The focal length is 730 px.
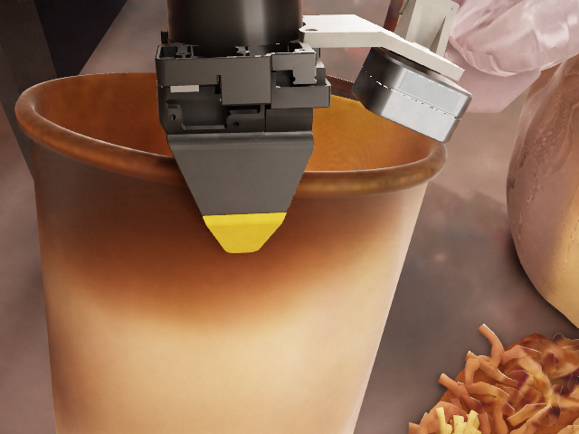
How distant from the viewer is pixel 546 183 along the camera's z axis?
83.2 cm

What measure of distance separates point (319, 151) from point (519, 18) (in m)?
0.170

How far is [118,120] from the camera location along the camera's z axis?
0.521 meters

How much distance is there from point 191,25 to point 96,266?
144 millimetres

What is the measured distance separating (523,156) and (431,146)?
48.3 cm

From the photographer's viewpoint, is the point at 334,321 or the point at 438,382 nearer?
the point at 334,321

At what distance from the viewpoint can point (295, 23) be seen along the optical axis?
29.5 cm

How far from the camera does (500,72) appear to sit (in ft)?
1.822

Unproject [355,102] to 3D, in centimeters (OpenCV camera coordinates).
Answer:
(4.9, -8.4, 53.2)

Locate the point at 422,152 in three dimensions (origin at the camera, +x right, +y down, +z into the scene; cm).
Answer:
(8.4, -4.1, 45.9)

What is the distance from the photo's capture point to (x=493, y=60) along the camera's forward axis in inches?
21.01

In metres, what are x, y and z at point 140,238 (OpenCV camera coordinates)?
(-0.072, 0.010, 0.351)

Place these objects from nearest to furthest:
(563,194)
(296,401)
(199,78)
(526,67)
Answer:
1. (199,78)
2. (296,401)
3. (526,67)
4. (563,194)

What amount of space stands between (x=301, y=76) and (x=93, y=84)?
0.866 feet

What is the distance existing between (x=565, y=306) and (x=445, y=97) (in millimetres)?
661

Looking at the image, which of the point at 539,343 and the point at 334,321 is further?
the point at 539,343

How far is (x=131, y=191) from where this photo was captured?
34.3cm

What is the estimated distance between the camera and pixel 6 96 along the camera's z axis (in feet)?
2.231

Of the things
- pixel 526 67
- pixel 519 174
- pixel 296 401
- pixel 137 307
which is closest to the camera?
pixel 137 307

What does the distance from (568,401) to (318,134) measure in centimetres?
48.0

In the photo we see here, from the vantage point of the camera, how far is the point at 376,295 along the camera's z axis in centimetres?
40.8

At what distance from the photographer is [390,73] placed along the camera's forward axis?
29.6cm
